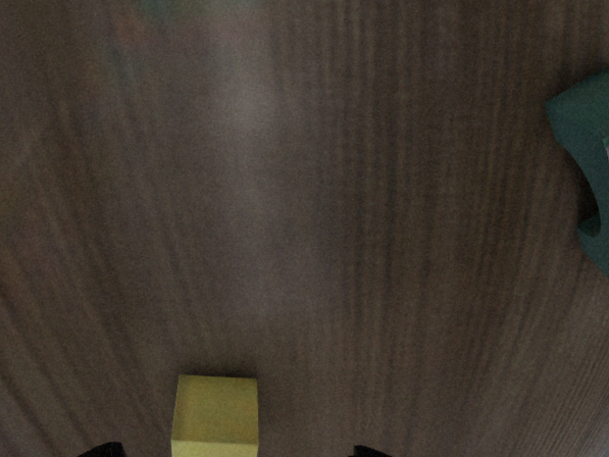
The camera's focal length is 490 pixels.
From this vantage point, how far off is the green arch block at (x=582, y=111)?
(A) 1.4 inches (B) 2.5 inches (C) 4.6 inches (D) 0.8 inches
C

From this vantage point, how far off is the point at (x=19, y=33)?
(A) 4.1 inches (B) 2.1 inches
A

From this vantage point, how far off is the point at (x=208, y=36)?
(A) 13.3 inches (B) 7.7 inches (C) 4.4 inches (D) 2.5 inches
C

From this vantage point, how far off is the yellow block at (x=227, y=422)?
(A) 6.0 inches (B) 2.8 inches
A

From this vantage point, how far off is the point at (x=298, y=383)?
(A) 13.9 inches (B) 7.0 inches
B

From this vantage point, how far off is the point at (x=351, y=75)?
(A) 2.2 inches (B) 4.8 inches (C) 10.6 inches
B

